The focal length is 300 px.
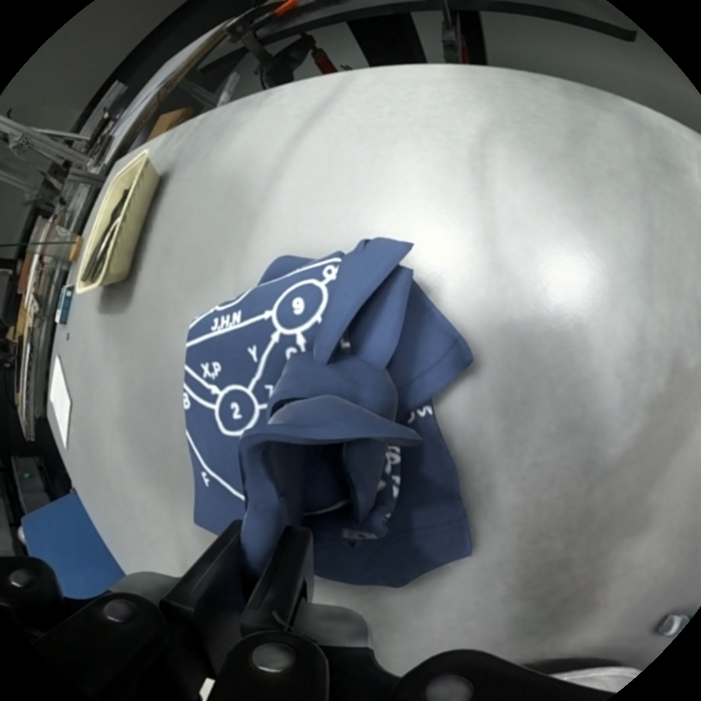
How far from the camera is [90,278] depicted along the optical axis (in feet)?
1.085

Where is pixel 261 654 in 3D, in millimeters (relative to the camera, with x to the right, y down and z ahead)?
(-10, 34, 20)

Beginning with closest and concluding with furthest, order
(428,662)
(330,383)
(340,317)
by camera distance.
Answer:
(428,662) → (330,383) → (340,317)

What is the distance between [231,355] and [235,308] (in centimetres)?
2.9

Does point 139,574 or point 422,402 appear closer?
point 139,574

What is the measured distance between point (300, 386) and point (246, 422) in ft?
0.223

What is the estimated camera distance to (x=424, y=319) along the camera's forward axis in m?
0.164

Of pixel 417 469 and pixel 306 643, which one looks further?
pixel 417 469

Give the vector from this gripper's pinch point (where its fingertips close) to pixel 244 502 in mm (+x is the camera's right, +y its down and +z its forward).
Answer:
(-40, 32, 82)

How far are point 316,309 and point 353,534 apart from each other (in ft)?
0.348

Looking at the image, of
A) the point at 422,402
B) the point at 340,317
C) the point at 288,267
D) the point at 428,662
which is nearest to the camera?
the point at 428,662

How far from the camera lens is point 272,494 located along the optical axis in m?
0.063

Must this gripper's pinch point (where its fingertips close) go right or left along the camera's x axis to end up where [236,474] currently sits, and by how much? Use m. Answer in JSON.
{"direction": "left", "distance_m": 0.044}

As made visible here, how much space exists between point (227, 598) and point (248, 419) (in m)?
0.122

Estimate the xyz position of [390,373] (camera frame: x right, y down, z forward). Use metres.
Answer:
(0.022, 0.013, 0.163)

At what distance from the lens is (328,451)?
137mm

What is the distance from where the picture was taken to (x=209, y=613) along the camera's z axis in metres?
0.031

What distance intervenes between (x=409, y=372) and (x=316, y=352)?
0.181ft

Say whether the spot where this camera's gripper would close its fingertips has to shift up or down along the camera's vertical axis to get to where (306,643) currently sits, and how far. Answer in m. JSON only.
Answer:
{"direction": "up", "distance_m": 0.018}

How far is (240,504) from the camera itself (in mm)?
145

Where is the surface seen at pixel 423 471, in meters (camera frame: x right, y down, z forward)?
(0.040, 0.067, 0.153)

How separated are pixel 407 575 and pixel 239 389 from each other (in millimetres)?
153

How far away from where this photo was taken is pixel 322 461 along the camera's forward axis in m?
0.140

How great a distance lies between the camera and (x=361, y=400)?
0.109 meters

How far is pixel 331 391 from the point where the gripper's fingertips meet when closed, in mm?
60

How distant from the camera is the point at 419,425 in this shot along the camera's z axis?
6.13 inches

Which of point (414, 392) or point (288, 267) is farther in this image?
point (288, 267)
